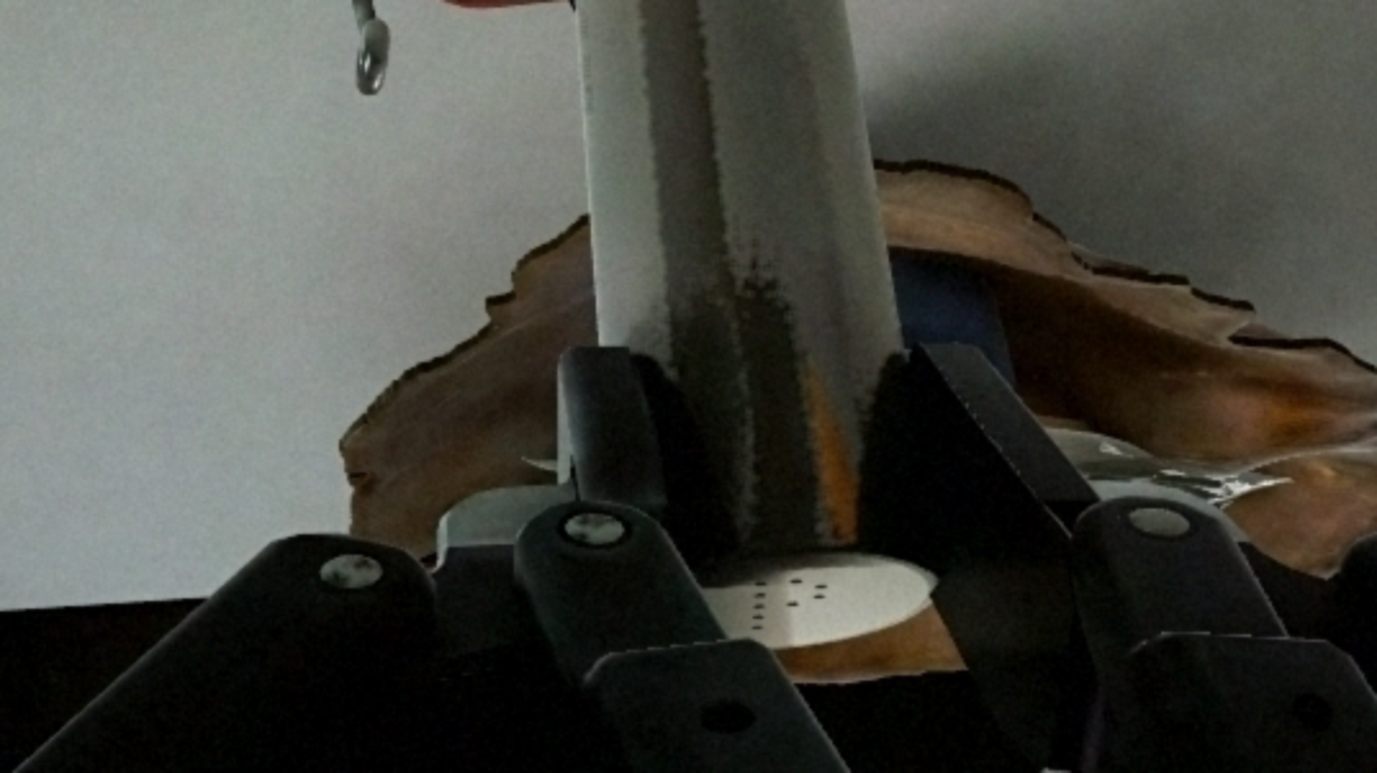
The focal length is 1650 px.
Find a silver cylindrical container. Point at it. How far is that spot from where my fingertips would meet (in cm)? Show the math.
Where the fingertips would meet: pixel (762, 427), depth ≈ 17.1 cm
Silver cylindrical container: pixel (720, 73), depth ≈ 17.4 cm
Ahead = object depth - fingertip depth = 17.4 - 17.1 = 0.3 cm
Right of the fingertips ≈ -0.4 cm
Down from the fingertips ≈ -3.7 cm
Total distance = sqrt(ahead^2 + right^2 + down^2) = sqrt(0.3^2 + (-0.4)^2 + (-3.7)^2) = 3.7 cm
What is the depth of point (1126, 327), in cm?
43.0
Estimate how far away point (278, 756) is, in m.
0.103
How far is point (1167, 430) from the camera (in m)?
0.447
